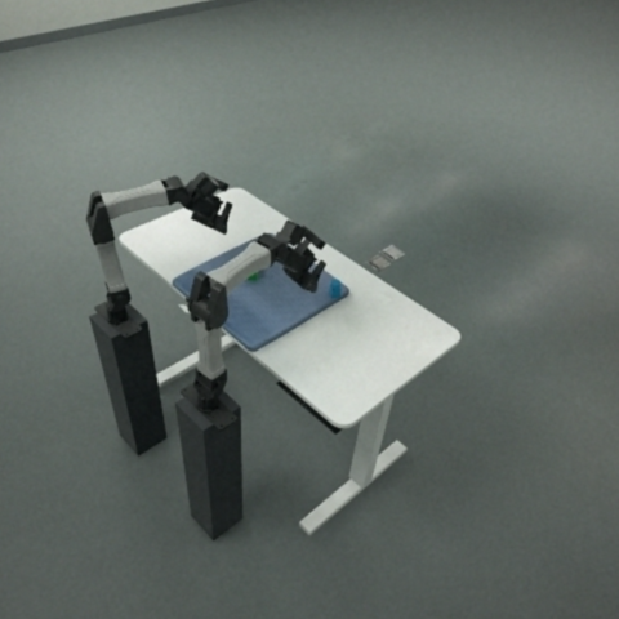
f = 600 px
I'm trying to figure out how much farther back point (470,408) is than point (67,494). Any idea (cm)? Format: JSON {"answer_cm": 47}
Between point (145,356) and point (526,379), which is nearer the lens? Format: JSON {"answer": "point (145,356)"}
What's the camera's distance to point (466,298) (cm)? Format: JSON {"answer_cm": 335}
